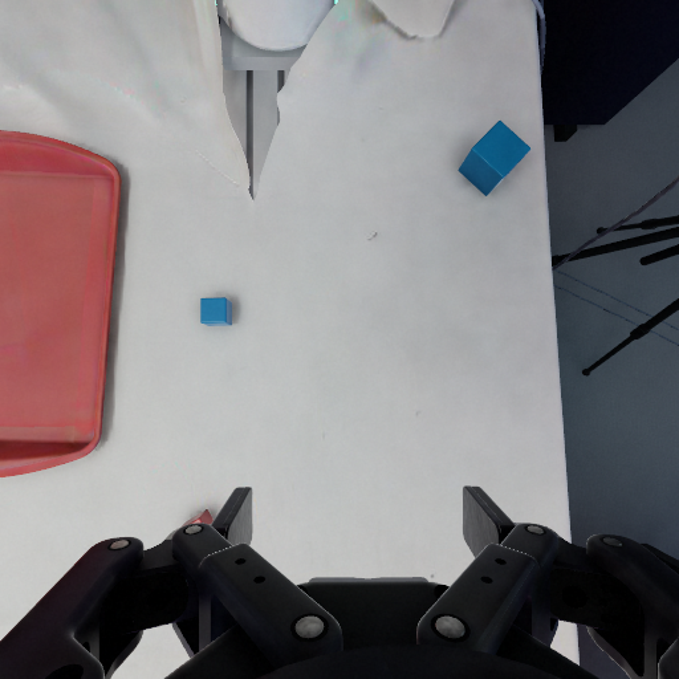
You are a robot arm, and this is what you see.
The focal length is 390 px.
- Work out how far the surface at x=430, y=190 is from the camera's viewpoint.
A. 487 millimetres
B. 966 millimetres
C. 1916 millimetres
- A
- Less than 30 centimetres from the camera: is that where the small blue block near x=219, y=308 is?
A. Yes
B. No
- B
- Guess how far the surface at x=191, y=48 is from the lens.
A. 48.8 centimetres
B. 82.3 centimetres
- A
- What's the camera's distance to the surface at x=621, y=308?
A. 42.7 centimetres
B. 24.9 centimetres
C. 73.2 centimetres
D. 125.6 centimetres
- D
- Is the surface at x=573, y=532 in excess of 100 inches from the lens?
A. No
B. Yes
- A
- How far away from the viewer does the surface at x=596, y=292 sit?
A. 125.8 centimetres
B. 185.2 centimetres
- A
